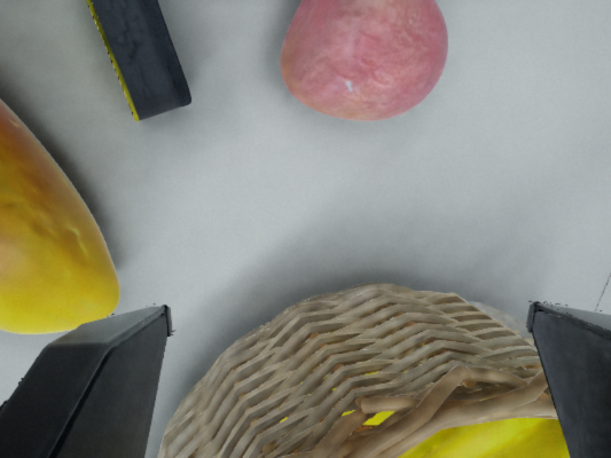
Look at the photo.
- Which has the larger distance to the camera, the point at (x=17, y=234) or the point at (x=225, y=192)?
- The point at (x=225, y=192) is further.
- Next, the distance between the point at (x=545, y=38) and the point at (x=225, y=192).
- Best guess: 0.162 m.
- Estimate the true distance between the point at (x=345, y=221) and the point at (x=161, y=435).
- Best guess: 0.122 m.
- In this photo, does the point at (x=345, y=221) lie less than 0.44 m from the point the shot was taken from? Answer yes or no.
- Yes.
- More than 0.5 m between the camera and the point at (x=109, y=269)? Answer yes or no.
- No.
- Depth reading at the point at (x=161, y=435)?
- 0.252 m from the camera.
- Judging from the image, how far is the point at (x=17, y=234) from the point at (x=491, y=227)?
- Approximately 0.203 m.
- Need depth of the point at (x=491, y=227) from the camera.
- Estimated at 0.279 m.
